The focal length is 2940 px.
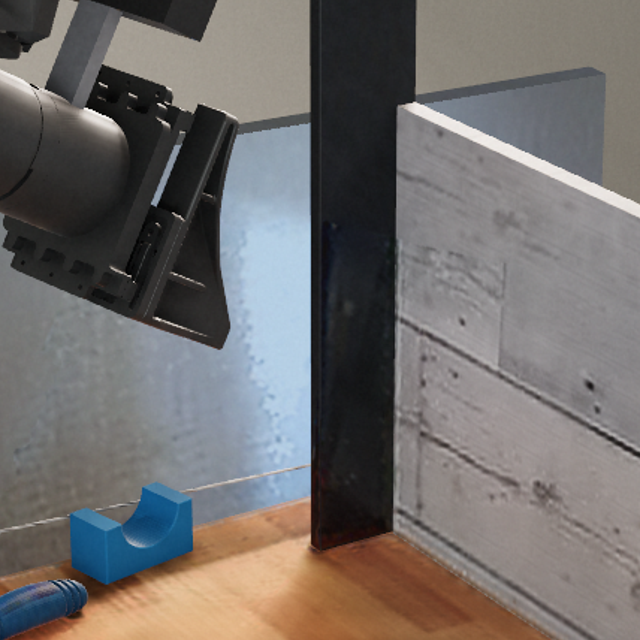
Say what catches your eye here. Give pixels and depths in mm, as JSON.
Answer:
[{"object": "blue toy", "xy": [142, 546], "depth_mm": 1521}]

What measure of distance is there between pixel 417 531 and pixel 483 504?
0.07 meters

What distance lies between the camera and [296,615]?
1479mm

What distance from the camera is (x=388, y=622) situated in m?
1.47

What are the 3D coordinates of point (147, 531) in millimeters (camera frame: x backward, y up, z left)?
(-1536, -111, 90)

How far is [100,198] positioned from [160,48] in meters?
2.08

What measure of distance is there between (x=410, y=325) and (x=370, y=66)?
13.9 cm

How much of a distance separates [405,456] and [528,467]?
0.11 m

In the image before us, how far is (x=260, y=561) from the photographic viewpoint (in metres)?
1.54

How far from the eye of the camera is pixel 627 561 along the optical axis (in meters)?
1.38

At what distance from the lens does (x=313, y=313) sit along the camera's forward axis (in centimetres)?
150.2

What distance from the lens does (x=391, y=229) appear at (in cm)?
150.3

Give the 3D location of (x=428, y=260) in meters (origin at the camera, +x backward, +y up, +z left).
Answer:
(-1.483, 0.030, -0.055)

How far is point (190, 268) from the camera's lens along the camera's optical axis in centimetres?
133.3

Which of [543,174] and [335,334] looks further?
[335,334]

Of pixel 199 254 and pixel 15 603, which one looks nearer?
pixel 199 254

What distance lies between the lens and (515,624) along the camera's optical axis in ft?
4.82

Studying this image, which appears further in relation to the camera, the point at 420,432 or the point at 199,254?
the point at 420,432
